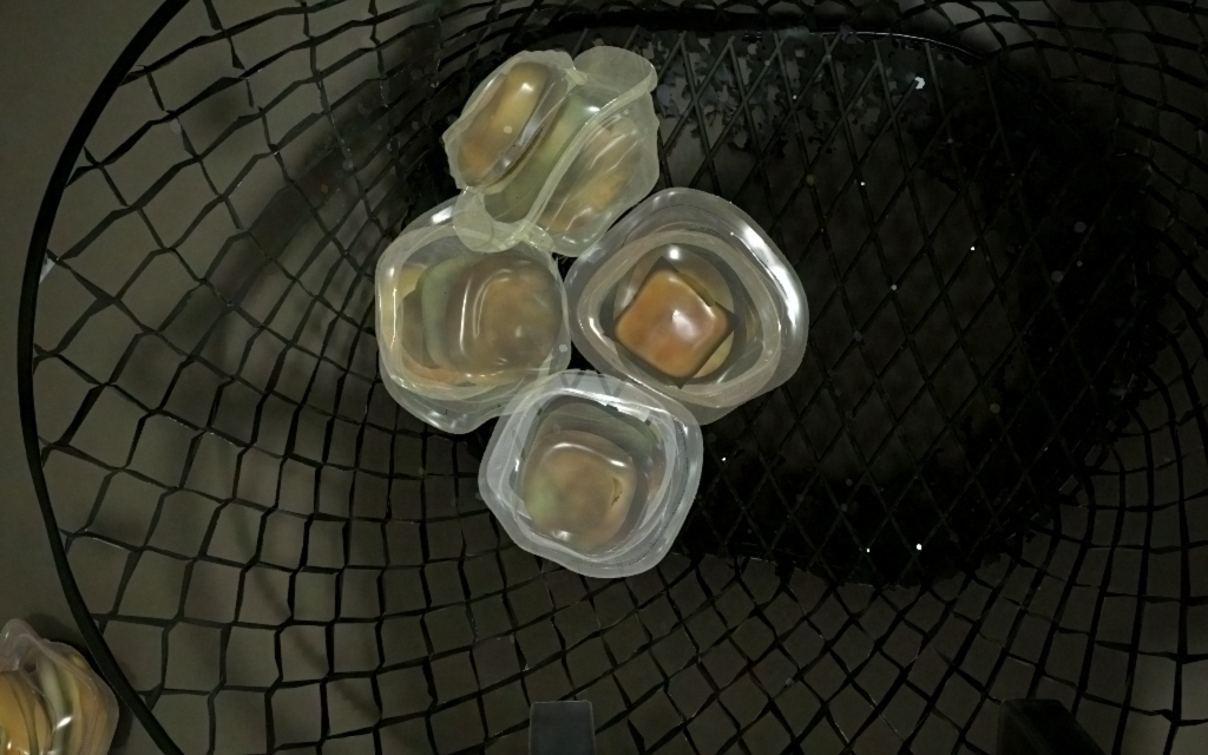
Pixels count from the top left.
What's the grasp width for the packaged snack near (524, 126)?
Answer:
Around 0.040 m
